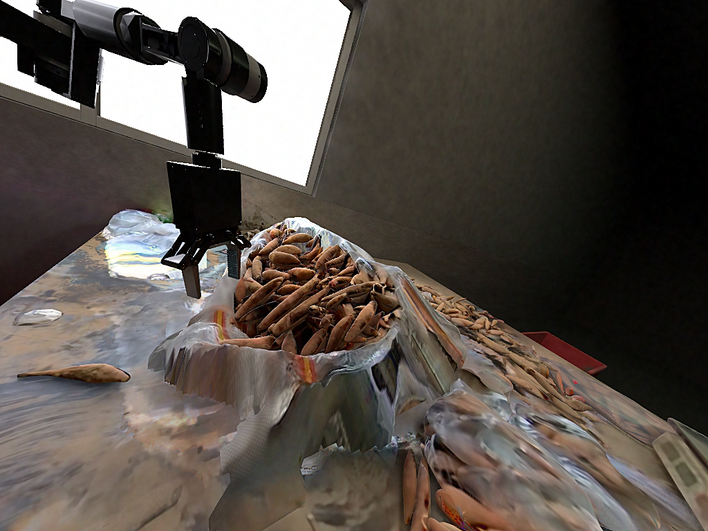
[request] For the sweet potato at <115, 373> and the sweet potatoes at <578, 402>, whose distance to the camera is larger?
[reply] The sweet potatoes.
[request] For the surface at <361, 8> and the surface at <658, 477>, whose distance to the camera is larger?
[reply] The surface at <361, 8>.
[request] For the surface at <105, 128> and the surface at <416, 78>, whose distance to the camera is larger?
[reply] The surface at <416, 78>.
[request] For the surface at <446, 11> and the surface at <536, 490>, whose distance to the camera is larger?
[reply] The surface at <446, 11>.
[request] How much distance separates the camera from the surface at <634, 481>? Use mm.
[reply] 487 mm.
